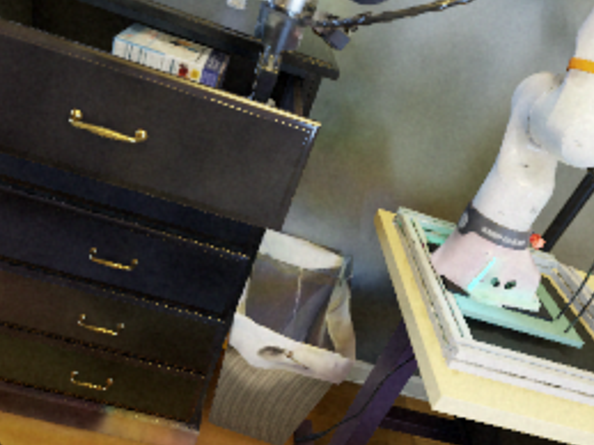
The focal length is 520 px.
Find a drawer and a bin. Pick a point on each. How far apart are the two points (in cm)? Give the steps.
Drawer: at (42, 221), depth ≈ 115.0 cm
Bin: at (283, 340), depth ≈ 137.7 cm
Offset in the image plane ≈ 61.3 cm
Depth offset = 137.7 - 115.0 = 22.7 cm
Total distance = sqrt(offset in the image plane^2 + depth offset^2) = sqrt(61.3^2 + 22.7^2) = 65.4 cm
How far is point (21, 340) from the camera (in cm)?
135.0
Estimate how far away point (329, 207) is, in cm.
167.0
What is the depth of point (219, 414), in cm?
165.0
